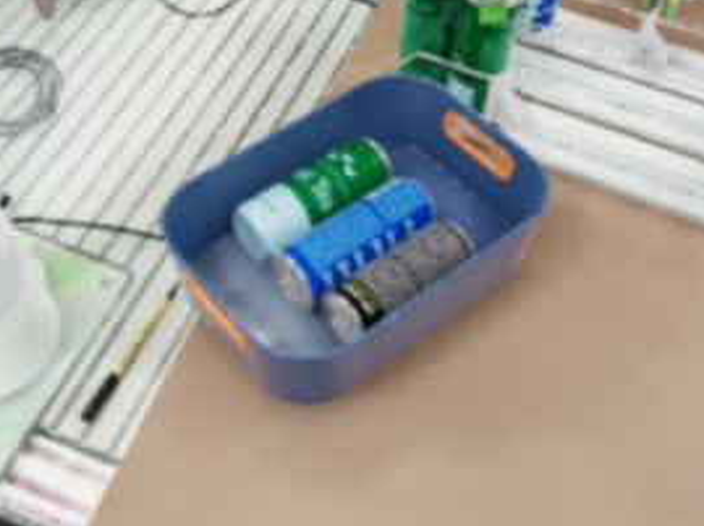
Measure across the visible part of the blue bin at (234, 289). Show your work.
Actual size ≈ 29.2 cm
Edge pixels: (209, 326), (493, 125)
Size in the image = sqrt((493 - 209)^2 + (326 - 125)^2) = 348 px
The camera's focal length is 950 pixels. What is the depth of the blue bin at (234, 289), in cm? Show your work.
Distance from the camera = focal length * actual size / size in the image = 950 * 29.2 / 348 = 79.7 cm
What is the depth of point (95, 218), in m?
1.018
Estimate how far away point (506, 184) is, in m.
0.804
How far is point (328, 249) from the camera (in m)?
0.742
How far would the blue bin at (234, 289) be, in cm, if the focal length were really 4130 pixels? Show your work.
Distance from the camera = focal length * actual size / size in the image = 4130 * 29.2 / 348 = 346.5 cm
